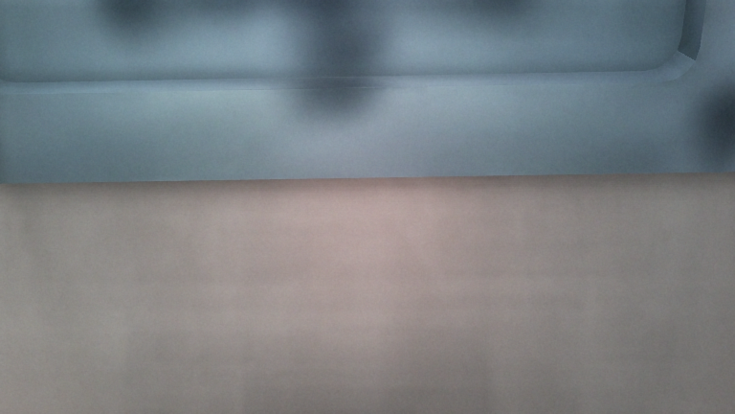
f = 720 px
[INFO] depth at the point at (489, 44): 6.6 cm.
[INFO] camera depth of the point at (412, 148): 6.6 cm.
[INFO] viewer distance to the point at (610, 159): 6.6 cm.
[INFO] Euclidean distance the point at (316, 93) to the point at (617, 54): 2.8 cm.
